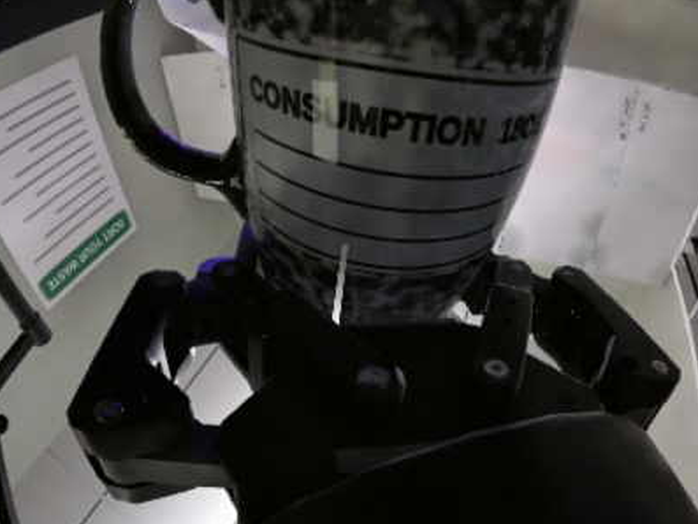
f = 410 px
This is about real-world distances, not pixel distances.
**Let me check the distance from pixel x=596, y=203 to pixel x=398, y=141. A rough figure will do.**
1.82 m

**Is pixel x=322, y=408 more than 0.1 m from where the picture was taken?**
No

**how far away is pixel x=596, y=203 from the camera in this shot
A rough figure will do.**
1.53 m

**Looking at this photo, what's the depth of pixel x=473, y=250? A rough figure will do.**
0.10 m

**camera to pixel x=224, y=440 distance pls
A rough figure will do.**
0.07 m

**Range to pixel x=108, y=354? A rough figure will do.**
0.08 m

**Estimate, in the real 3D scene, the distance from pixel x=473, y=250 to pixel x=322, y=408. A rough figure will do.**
0.05 m

